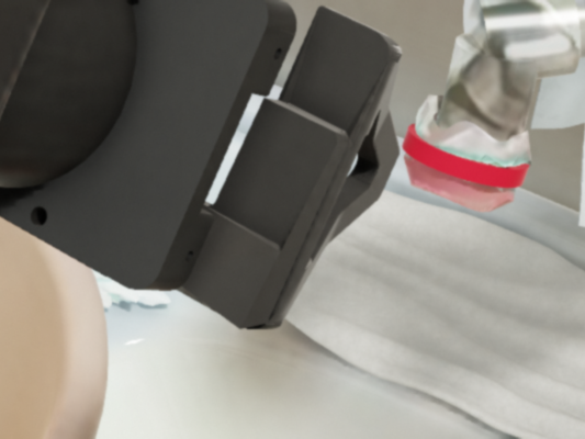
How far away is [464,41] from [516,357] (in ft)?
0.791

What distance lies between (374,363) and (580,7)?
248 millimetres

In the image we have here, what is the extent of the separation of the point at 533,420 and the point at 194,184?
0.430 m

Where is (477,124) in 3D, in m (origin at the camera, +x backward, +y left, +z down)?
(-0.637, -0.056, -0.029)

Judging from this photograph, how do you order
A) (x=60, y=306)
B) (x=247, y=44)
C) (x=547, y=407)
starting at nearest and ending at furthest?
1. (x=247, y=44)
2. (x=60, y=306)
3. (x=547, y=407)

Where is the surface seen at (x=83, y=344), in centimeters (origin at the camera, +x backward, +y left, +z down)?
(-71.2, 7.0, 4.2)

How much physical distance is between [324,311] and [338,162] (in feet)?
1.410

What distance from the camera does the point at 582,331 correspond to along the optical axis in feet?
2.838

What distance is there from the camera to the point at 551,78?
0.691m

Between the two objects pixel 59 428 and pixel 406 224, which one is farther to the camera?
pixel 406 224

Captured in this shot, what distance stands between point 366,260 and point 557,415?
11.1cm

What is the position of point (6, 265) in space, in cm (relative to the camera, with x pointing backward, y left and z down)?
(-77.4, 10.5, 1.7)

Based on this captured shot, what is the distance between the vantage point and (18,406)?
76.2cm

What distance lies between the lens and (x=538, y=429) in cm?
82.5

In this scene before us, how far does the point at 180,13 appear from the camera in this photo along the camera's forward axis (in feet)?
1.391

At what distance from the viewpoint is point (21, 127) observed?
0.403 metres

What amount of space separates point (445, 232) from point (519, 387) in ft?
0.291

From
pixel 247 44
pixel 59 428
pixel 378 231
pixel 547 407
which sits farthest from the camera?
pixel 378 231

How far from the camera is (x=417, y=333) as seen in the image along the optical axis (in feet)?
2.815

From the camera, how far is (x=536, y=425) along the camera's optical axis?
826mm

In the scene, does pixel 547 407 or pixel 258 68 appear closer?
pixel 258 68

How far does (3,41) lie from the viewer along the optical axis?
0.368 metres

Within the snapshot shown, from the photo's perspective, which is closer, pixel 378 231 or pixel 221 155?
pixel 221 155
